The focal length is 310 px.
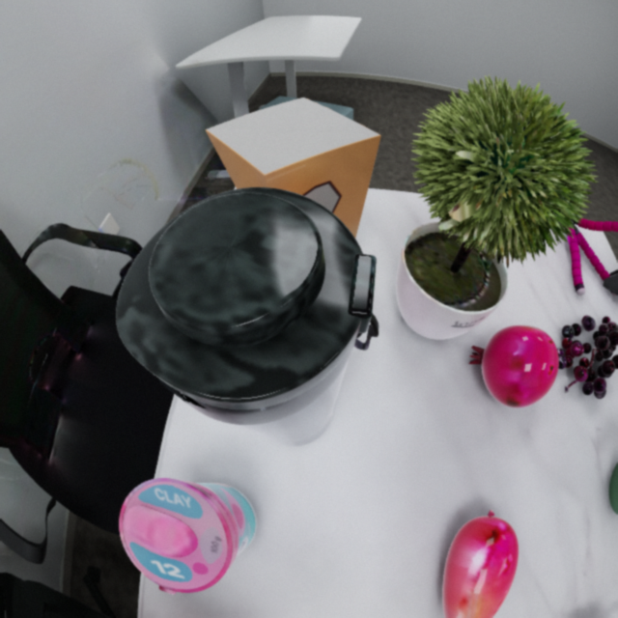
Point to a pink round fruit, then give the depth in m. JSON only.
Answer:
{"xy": [517, 368], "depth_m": 0.208}

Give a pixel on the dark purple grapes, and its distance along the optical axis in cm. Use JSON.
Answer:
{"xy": [607, 340], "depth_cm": 23.7}

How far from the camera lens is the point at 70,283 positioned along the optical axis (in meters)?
0.807

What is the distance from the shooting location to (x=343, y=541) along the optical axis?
0.207 m

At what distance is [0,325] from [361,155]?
72.2cm

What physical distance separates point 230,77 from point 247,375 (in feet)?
4.875

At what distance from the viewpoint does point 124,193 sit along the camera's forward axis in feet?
3.303

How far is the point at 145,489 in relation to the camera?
150 mm

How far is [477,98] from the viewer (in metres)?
0.116

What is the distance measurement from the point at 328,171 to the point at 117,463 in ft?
2.083

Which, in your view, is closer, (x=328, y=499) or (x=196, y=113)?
(x=328, y=499)

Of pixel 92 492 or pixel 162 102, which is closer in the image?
pixel 92 492

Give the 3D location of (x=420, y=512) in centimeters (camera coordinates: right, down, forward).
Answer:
(9.5, 17.3, 21.5)

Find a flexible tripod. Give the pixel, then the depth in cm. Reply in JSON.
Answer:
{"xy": [576, 266], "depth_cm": 31.9}

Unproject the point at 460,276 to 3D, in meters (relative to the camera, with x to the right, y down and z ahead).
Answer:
(0.128, -0.027, 0.243)

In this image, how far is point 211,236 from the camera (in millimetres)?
89

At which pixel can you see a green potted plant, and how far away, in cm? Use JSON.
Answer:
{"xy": [526, 156], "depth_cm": 11.7}

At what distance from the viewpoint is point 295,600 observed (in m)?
0.180

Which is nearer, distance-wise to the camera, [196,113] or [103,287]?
[103,287]

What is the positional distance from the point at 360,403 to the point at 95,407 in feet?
1.958

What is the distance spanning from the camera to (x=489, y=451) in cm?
23.6
